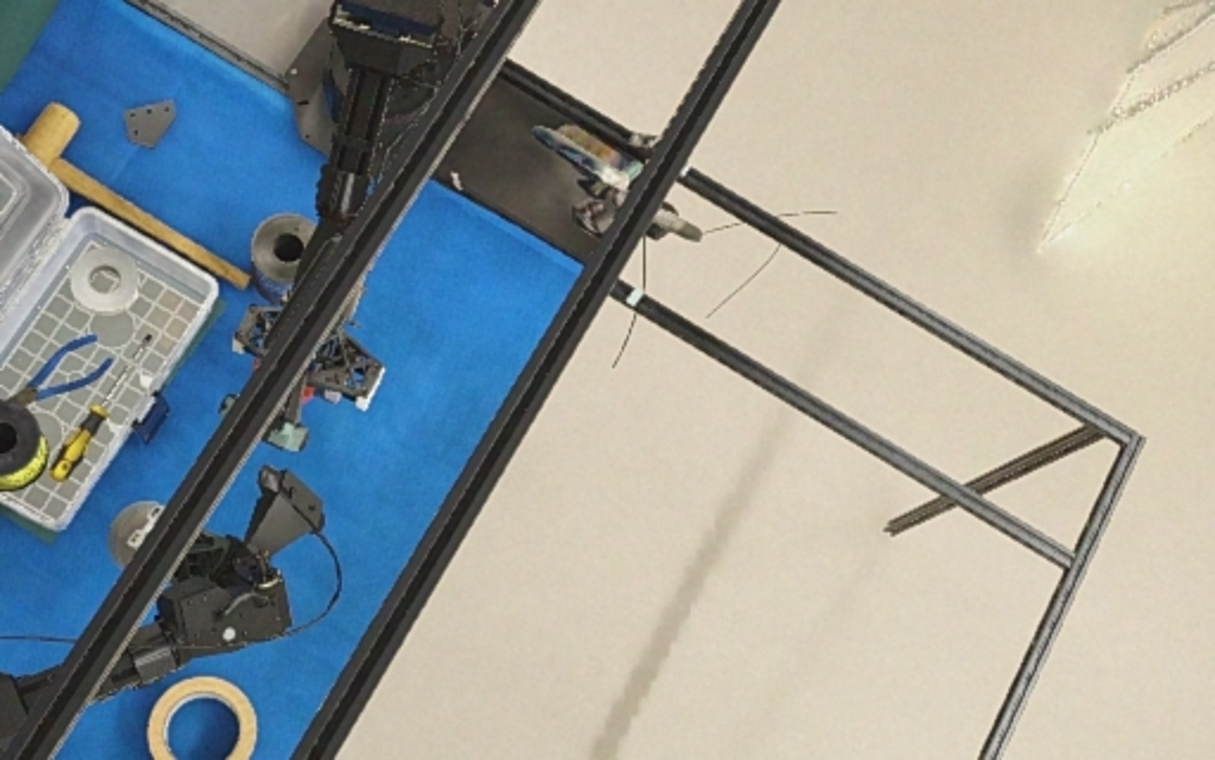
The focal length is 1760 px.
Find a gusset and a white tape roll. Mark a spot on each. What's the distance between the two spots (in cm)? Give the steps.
Gusset: at (155, 124), depth ≈ 200.8 cm
White tape roll: at (119, 300), depth ≈ 193.1 cm
Difference in the image plane ≈ 20.5 cm
Depth difference = 200.8 - 193.1 = 7.7 cm
Straight-line distance = sqrt(difference in the image plane^2 + depth difference^2) = sqrt(20.5^2 + 7.7^2) = 21.9 cm
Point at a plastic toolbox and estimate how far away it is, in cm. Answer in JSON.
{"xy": [51, 298], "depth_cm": 193.5}
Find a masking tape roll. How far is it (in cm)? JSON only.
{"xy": [217, 685], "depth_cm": 182.4}
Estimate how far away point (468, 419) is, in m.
2.001
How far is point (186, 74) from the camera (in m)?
2.033
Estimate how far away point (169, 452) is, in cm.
192.4
